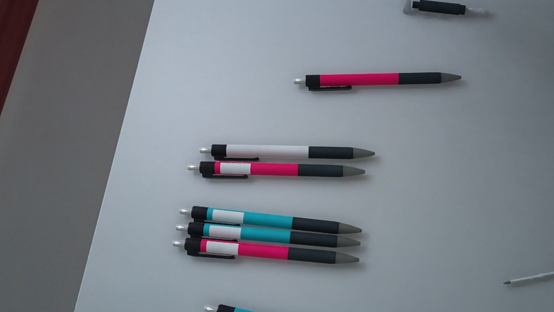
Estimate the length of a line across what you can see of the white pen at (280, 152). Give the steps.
True span ≈ 14.1 cm
Opposite edges: (201, 152), (374, 152)
Span in the image = 374 − 201 = 173 px
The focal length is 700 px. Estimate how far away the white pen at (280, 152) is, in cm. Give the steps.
Distance = focal length × true span / span in the image = 700 × 14.1 / 173 = 57.1 cm
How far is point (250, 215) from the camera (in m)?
0.536
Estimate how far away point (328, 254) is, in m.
0.520
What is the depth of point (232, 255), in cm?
52.7
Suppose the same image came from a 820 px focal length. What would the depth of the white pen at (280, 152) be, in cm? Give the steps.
Distance = focal length × true span / span in the image = 820 × 14.1 / 173 = 66.8 cm
